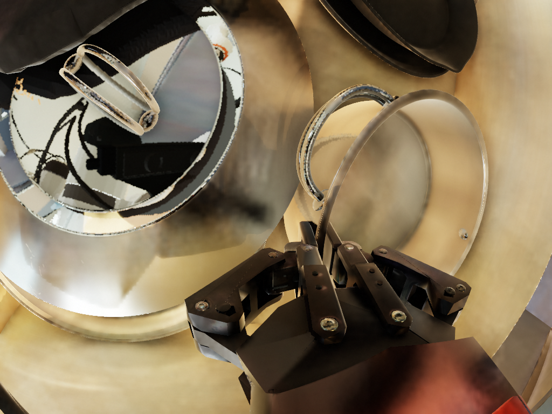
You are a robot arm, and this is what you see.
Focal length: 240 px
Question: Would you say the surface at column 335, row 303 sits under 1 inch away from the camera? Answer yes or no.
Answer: no

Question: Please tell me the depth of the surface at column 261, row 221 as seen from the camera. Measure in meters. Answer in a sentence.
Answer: Seen from the camera, the surface at column 261, row 221 lies at a depth of 0.163 meters.

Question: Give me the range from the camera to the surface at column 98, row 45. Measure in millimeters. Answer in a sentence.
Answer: Relative to the camera, the surface at column 98, row 45 sits at a depth of 84 millimeters.

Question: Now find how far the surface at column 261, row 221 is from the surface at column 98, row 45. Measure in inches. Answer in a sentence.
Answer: The surface at column 261, row 221 lies at a distance from the surface at column 98, row 45 of about 6.0 inches.

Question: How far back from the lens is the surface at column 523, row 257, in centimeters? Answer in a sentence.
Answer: The camera is separated from the surface at column 523, row 257 by 15.4 centimeters.

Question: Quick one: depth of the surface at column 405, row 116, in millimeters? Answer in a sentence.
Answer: The surface at column 405, row 116 sits 225 millimeters from the camera.

